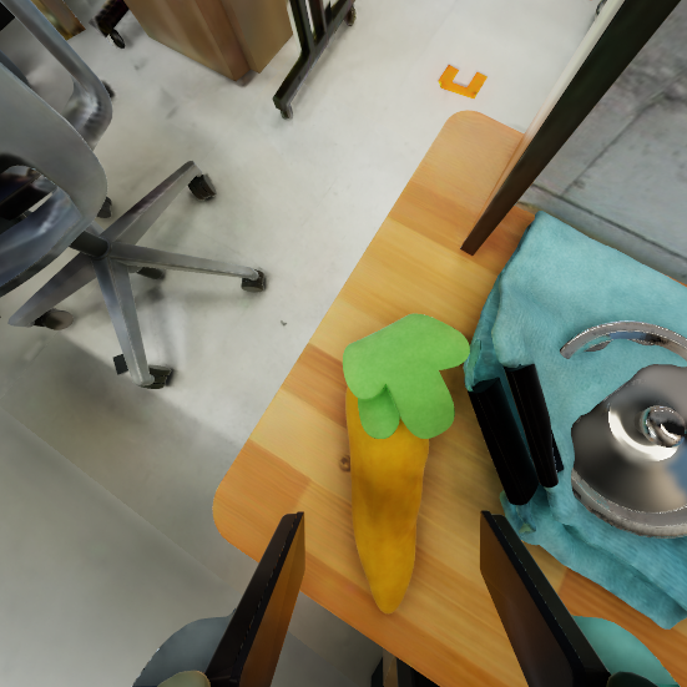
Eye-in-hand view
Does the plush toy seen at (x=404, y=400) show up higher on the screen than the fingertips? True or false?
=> true
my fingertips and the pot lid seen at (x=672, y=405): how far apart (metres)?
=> roughly 0.144 metres
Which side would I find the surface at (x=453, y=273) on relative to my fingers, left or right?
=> right
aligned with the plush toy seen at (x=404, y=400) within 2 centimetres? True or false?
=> false
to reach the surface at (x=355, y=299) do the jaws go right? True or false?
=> false
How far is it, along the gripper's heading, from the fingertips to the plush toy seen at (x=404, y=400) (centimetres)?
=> roughly 1.0 centimetres
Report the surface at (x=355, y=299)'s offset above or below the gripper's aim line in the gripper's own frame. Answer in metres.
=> 0.088 metres up
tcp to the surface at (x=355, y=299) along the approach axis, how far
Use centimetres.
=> roughly 5.6 centimetres
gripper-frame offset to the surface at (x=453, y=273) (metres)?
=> 0.040 metres right, 0.104 metres up and 0.059 metres forward
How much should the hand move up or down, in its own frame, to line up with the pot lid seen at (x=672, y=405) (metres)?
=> 0.034 metres up
